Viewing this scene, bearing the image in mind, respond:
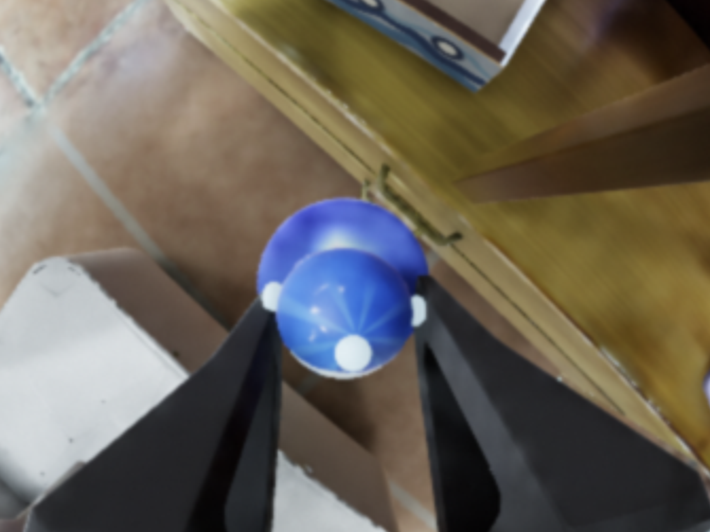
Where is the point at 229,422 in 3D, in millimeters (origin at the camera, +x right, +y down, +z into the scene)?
(-16, 21, 66)

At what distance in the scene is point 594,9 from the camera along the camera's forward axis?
1.037 ft

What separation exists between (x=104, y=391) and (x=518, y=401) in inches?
18.94

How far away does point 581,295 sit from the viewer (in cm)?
33.4

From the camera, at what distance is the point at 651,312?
339mm

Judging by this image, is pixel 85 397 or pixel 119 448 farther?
pixel 85 397

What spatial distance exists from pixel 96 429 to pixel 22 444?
0.10 m

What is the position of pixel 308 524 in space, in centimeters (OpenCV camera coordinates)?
(-4.2, 26.2, 47.7)

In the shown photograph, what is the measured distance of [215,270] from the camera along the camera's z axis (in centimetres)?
68.4

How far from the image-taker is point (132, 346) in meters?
0.45

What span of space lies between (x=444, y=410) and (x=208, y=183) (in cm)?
62.4

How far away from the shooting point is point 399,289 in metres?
0.10

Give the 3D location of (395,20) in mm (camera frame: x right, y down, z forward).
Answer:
(26, -144, 280)

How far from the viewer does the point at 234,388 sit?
74 millimetres

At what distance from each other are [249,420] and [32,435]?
0.52m

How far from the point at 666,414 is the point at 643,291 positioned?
0.348ft

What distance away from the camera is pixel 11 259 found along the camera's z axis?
26.28 inches

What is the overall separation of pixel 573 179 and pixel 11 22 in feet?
2.78

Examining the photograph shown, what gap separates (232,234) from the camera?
68.0 cm
